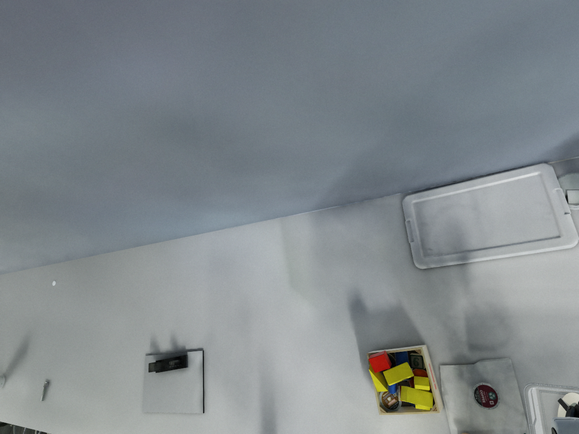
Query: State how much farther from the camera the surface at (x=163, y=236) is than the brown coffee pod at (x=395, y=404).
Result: 52.6 cm.
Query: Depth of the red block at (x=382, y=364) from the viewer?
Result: 74.8 cm.
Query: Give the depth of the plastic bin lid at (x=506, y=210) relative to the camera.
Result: 76.8 cm.
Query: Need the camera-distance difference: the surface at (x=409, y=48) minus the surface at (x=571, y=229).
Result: -27.1 cm.
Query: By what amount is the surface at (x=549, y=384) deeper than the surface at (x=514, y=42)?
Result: 24.3 cm.
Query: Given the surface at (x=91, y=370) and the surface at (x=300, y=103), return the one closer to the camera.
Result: The surface at (x=300, y=103).
